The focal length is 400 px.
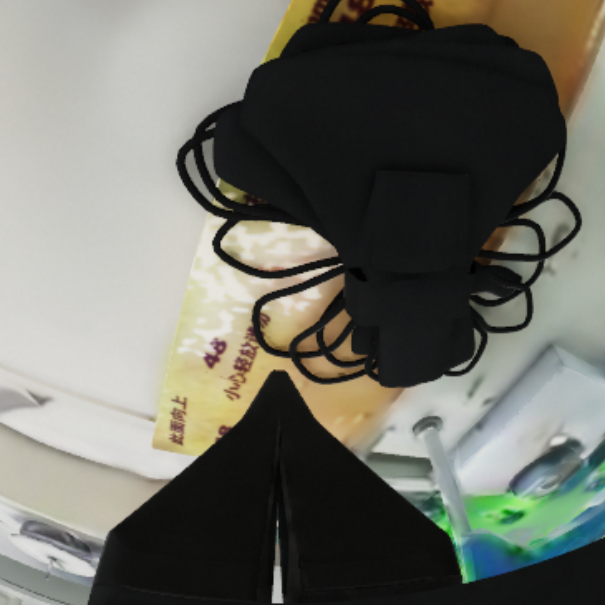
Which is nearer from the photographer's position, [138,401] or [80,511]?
[138,401]

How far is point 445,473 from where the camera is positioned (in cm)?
30.6

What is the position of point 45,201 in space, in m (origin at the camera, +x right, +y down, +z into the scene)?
(-0.168, -0.063, 0.216)

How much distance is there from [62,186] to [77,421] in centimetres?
39.7

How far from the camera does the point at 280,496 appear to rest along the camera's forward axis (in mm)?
91

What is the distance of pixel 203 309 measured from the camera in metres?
0.260

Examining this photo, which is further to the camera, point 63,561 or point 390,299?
point 63,561

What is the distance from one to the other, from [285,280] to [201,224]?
0.063 metres

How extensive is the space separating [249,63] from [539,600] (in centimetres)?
22.7

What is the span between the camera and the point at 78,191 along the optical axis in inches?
8.44

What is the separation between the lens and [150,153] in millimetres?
205

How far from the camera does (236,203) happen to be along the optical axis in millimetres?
210

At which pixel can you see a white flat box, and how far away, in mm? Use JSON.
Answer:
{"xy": [574, 392], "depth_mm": 314}

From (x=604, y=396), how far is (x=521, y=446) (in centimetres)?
10.5

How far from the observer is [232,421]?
32.7cm

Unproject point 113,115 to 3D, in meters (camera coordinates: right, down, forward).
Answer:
(-0.108, -0.105, 0.191)

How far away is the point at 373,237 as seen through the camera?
0.186m

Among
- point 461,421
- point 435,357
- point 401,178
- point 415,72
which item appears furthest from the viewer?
point 461,421

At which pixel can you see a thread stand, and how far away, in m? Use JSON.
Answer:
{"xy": [483, 546], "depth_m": 0.231}
